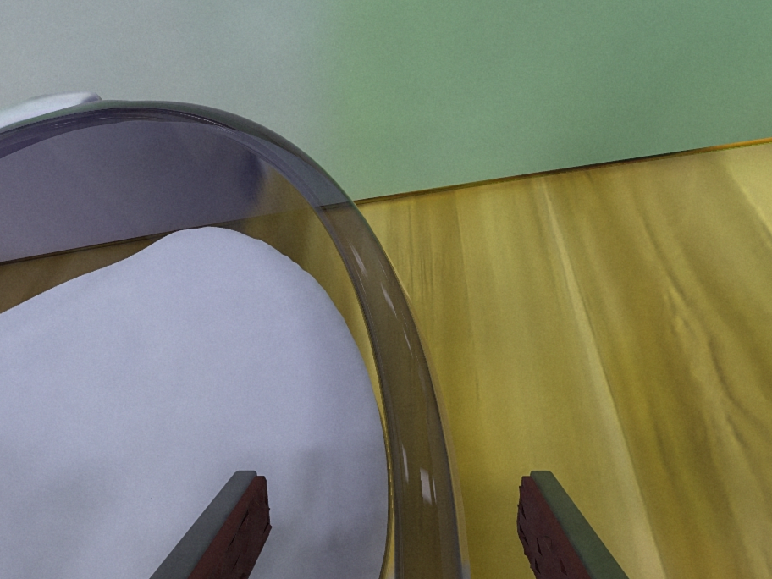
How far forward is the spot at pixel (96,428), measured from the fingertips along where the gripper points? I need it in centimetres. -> 5.7cm
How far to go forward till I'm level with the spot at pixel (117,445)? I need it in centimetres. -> 5.0cm
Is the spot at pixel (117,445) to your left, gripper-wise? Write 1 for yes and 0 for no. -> 1
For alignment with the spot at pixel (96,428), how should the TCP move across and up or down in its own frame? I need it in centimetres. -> left: 13.3cm, down: 1.5cm
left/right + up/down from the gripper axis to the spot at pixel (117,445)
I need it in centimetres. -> left: 11.8cm, down: 1.8cm
